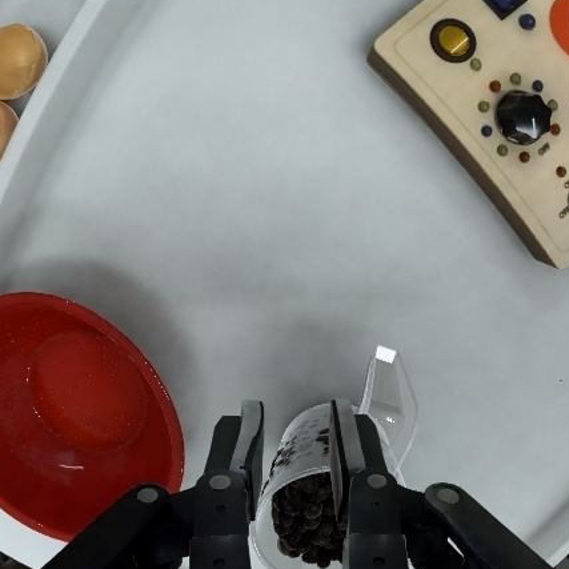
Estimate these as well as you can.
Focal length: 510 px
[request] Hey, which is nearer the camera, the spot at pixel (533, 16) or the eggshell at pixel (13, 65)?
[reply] The spot at pixel (533, 16) is closer to the camera.
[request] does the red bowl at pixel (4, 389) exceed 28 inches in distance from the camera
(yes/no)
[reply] no
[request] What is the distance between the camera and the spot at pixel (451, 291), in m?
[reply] That's 0.28 meters.
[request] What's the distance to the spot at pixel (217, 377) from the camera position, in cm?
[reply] About 30 centimeters.
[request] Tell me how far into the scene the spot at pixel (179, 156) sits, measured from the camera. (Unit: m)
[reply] Around 0.27 meters.
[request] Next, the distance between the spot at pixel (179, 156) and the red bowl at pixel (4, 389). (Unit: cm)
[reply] Around 19 centimeters.
